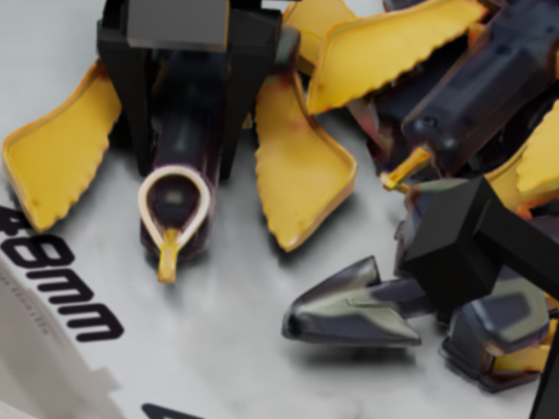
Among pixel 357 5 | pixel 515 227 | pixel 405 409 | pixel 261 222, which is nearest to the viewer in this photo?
pixel 515 227

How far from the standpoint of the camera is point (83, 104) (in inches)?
57.69

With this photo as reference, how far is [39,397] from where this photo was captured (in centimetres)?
134.0

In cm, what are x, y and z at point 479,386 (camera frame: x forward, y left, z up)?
(135.2, -8.8, -7.8)

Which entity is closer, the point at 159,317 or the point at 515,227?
the point at 515,227

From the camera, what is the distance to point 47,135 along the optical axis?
1.448m

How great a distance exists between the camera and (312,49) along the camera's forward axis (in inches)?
59.25

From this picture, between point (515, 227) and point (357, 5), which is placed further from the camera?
point (357, 5)

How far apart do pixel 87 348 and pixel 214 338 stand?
0.057 meters

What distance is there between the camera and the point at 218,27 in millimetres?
1322

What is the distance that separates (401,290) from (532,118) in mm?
140

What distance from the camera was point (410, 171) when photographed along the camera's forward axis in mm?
1394

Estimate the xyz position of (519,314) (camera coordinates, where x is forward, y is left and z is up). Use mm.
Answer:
(1341, -104, -46)

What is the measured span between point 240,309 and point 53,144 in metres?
0.128

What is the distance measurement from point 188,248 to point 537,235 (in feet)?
1.108

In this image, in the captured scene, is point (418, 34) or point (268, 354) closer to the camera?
point (268, 354)

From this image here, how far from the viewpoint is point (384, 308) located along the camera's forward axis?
1.349 metres

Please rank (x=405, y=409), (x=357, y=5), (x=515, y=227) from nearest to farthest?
(x=515, y=227) < (x=405, y=409) < (x=357, y=5)

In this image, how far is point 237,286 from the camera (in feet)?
4.598

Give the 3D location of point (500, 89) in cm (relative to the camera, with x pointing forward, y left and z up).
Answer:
(142.0, -10.2, 5.6)

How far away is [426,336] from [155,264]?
5.11 inches

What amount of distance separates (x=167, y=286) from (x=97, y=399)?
0.081 metres

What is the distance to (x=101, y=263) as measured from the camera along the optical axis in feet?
4.625
